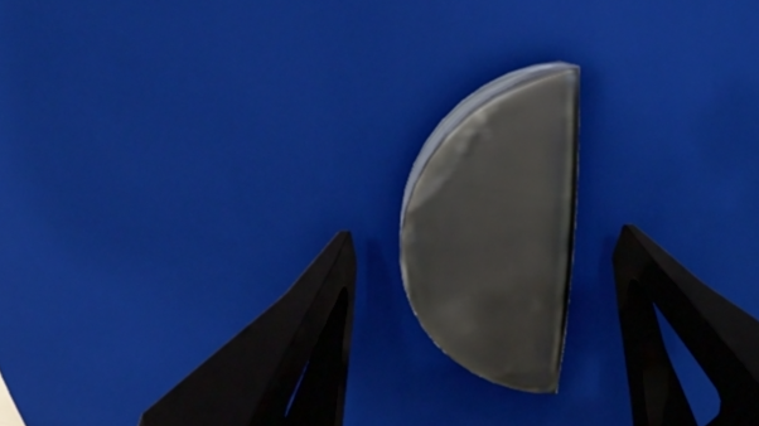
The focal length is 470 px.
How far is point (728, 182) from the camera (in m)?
0.148
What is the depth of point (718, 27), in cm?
13.2
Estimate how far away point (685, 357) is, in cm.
17.0
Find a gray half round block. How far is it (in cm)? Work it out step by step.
Location: (458, 230)
Endpoints: (401, 217), (574, 228)
Apparent size = √((574 - 401)² + (228 - 217)²) = 173 px
Physical size ≈ 4.7 cm
Depth = focal length · physical size / apparent size = 470 · 4.7 / 173 = 12.8 cm
